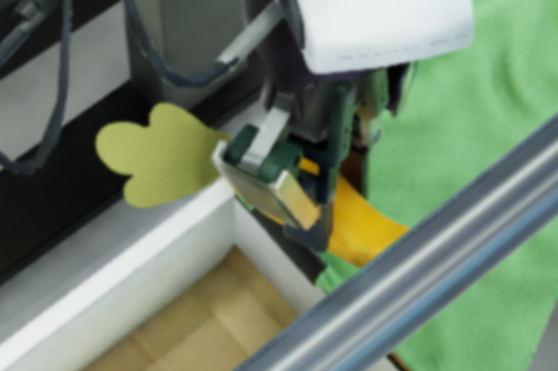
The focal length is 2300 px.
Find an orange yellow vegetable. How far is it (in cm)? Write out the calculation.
Location: (186, 157)
Endpoints: (117, 172), (219, 130)
Span in the image = √((219 − 117)² + (172 − 130)²) = 110 px
True span ≈ 5.1 cm
Depth = focal length × true span ÷ span in the image = 2300 × 5.1 ÷ 110 = 106.6 cm
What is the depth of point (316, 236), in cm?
102.0
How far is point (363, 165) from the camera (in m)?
1.02
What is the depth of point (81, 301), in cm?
112.3
